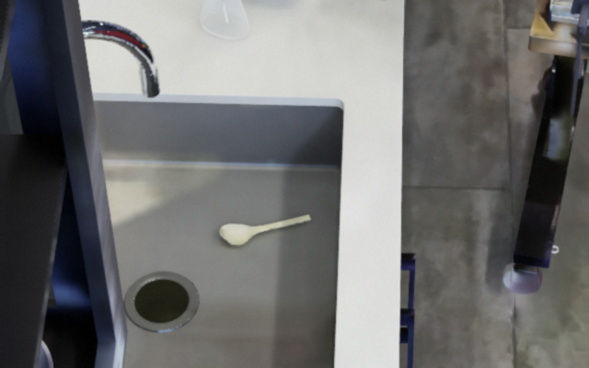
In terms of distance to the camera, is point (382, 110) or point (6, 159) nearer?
point (6, 159)

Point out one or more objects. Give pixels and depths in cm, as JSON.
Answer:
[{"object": "clear soap pump bottle", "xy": [226, 27], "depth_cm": 298.0}, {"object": "spoon", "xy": [242, 234], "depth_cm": 296.0}]

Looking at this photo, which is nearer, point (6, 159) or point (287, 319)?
point (6, 159)

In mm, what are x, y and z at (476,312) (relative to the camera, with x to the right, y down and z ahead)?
(353, 249, 3720)

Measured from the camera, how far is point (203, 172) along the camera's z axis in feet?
9.989

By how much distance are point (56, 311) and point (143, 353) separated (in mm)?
966

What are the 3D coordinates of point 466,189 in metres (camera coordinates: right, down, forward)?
(0.351, 0.012, 3.917)

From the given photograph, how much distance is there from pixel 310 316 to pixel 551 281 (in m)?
1.024

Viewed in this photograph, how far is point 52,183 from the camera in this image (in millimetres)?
1627

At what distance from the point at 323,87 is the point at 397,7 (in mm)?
207

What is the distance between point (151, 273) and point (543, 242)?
3.261ft

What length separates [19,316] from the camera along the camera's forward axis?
153.9cm

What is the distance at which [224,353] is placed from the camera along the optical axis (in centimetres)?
282.1

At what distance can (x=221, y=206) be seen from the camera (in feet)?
9.841

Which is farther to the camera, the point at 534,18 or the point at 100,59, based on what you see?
the point at 534,18

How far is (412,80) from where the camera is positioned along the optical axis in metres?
4.114

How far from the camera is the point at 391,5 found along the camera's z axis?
9.982ft

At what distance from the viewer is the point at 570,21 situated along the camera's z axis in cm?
317.3
